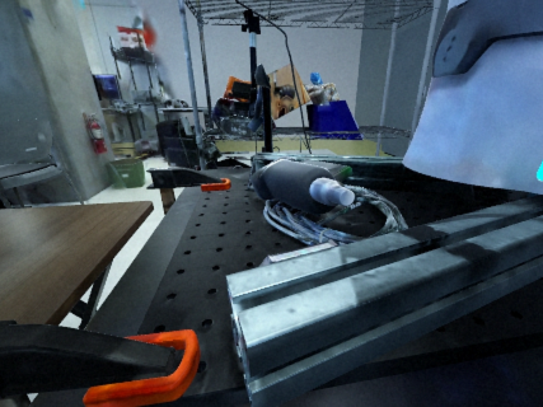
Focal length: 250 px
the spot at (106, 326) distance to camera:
0.16 m
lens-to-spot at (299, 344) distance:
0.09 m
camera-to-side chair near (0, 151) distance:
1.59 m
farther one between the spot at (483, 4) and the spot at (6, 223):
the spot at (6, 223)
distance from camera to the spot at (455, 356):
0.12 m
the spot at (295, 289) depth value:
0.12 m
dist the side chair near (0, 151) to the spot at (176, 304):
2.13 m
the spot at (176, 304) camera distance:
0.15 m
